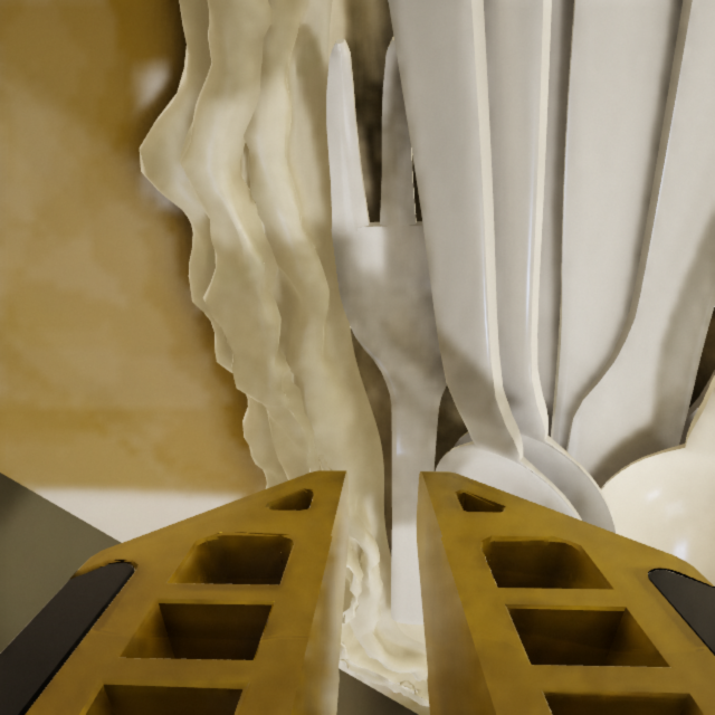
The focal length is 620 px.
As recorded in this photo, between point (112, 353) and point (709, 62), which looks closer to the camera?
point (709, 62)

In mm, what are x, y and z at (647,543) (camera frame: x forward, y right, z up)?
(118, 55, -35)

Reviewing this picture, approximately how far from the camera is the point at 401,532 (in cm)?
12.1

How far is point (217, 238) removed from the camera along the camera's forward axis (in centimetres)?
7.9

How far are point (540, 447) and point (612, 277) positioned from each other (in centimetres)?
3.1

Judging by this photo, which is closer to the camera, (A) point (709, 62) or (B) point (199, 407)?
(A) point (709, 62)

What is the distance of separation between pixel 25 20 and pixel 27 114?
12mm

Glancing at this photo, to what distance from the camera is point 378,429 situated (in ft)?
0.38

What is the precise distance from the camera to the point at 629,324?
0.09m

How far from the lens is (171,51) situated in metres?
0.08

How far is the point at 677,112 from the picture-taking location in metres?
0.07

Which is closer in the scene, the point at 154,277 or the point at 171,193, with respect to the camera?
the point at 171,193

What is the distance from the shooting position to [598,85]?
0.07m

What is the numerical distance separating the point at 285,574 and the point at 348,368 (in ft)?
0.15

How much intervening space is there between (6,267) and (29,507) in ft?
0.22

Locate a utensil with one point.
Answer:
(467,242)

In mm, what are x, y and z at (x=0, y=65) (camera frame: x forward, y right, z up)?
(79, -46, 37)

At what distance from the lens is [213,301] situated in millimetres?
86

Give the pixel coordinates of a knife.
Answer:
[599,207]
